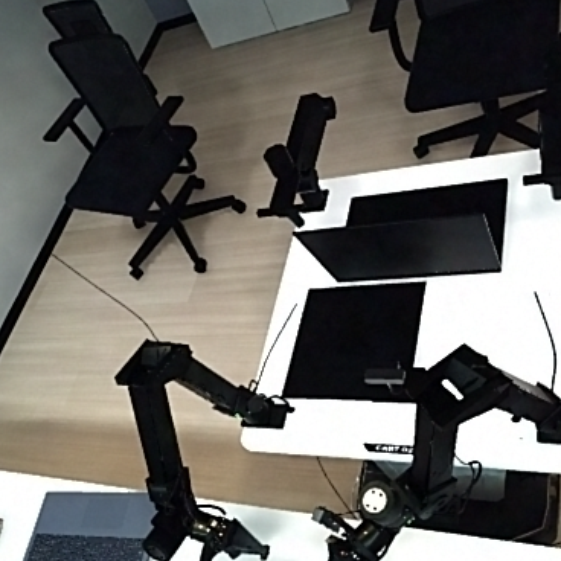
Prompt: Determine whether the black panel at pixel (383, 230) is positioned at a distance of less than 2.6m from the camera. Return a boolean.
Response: True

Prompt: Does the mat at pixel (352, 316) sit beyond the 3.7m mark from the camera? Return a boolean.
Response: False

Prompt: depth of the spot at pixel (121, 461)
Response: Roughly 2.46m

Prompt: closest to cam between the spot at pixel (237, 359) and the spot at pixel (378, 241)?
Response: The spot at pixel (378, 241)

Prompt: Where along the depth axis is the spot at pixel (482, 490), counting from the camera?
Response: Roughly 1.66m

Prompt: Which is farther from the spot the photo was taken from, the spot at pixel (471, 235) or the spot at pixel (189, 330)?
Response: The spot at pixel (189, 330)

